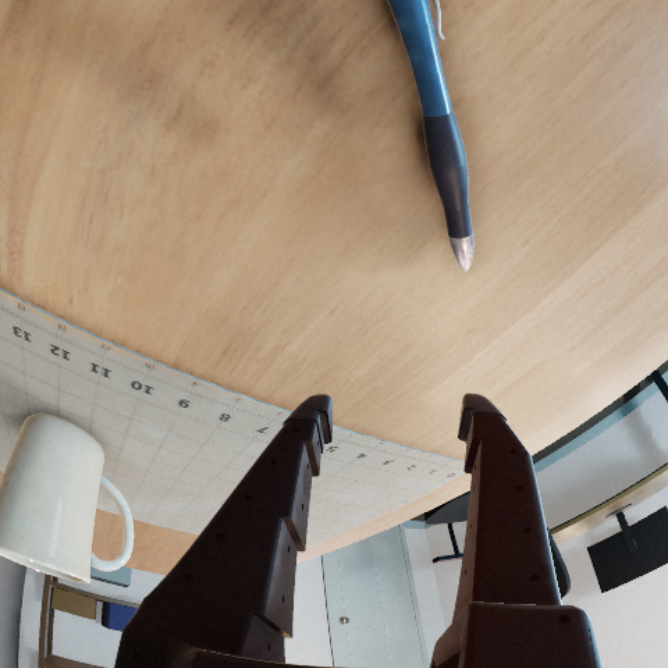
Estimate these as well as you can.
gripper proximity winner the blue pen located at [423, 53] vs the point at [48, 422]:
the blue pen located at [423, 53]
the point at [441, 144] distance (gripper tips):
7.9 centimeters
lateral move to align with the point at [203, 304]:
7.3 centimeters to the left
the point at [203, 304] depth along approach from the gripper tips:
5.7 centimeters
